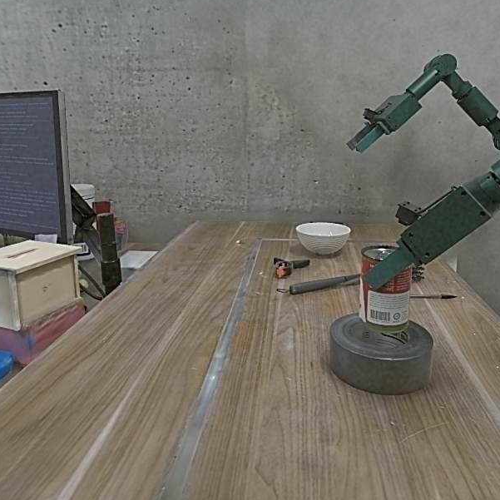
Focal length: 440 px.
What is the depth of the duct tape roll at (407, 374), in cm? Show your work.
True size ≈ 13.4 cm
Opposite edges: (329, 348), (432, 362)
Size in pixels = √((432 - 329)² + (362 - 348)²) = 104 px
Depth = focal length × true size / size in pixels = 440 × 13.4 / 104 = 56.7 cm
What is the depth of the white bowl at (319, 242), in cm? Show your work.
True size ≈ 12.1 cm
Opposite edges: (299, 239), (347, 239)
Size in pixels = 347 - 299 = 48 px
Depth = focal length × true size / size in pixels = 440 × 12.1 / 48 = 110.9 cm
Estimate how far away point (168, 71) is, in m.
1.48
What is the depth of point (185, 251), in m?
1.18
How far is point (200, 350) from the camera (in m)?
0.67
